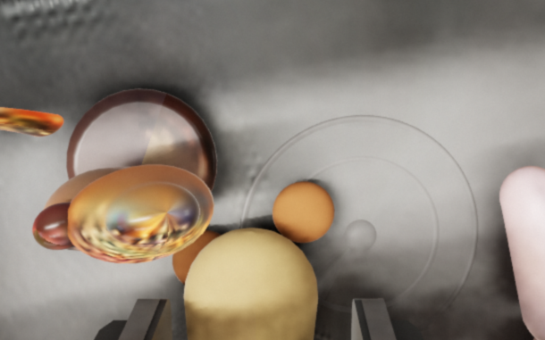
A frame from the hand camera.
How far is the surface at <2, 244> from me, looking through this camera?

19.8 cm

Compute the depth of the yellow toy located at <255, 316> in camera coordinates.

17.4 cm

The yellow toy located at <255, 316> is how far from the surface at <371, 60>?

6.8 cm

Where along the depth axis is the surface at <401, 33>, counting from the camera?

19.7 cm

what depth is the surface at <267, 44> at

19.6 cm

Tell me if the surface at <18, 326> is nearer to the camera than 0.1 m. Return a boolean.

False

